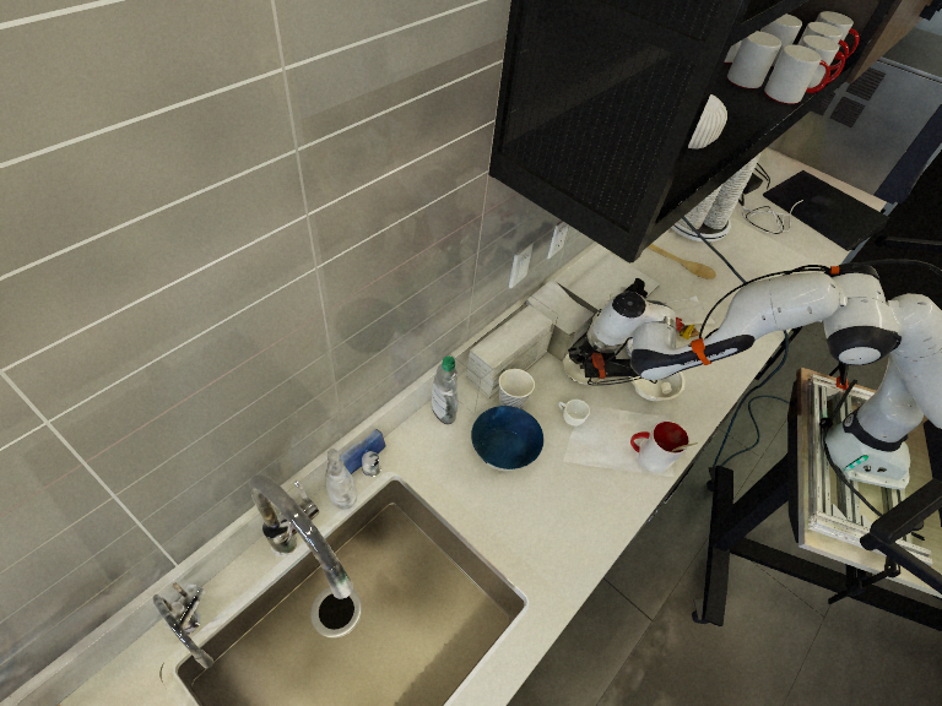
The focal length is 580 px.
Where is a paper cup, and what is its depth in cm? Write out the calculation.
Pixel: (514, 383)
Endpoints: (516, 369), (516, 406)
Size in pixels = 406 − 369 = 37 px
Real size ≈ 9.6 cm
Depth = focal length × real size / size in pixels = 580 × 9.6 / 37 = 150.5 cm
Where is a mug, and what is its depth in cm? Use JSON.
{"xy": [783, 83], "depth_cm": 128.3}
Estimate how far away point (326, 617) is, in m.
1.29
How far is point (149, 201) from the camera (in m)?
0.62
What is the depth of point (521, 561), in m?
1.26
